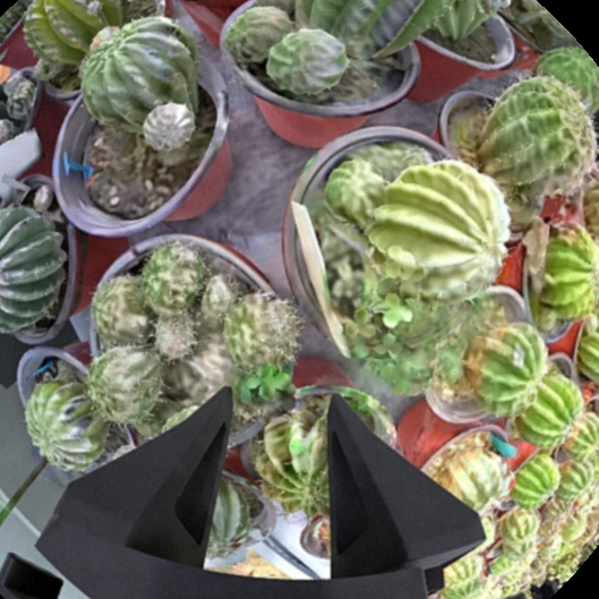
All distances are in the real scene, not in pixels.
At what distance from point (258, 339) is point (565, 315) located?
0.208m

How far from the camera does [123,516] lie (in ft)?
0.100

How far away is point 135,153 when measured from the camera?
0.424ft

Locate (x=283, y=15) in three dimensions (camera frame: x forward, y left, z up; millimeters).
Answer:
(88, 4, 146)

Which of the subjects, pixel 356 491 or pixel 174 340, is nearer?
pixel 356 491

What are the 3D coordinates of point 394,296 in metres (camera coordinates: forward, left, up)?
(0.081, -0.029, 0.001)

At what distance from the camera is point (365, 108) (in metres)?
0.113

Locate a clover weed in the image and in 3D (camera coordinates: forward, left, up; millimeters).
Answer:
(281,379), at (99, 6, -30)

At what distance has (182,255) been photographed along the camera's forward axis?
108 millimetres

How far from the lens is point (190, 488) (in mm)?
76

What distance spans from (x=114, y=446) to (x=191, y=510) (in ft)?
0.468

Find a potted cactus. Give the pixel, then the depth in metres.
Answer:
[139, 86], 0.074 metres

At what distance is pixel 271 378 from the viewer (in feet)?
0.327

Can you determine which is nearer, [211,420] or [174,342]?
[211,420]

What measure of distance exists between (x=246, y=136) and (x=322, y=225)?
133mm

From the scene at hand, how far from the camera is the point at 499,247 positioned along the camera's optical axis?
81 mm

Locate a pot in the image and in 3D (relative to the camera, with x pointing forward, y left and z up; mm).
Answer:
[326,63], at (85, -14, 97)

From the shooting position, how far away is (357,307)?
0.135 metres

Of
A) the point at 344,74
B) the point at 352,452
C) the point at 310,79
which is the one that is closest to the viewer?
the point at 352,452

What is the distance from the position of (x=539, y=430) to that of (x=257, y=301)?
0.239 metres
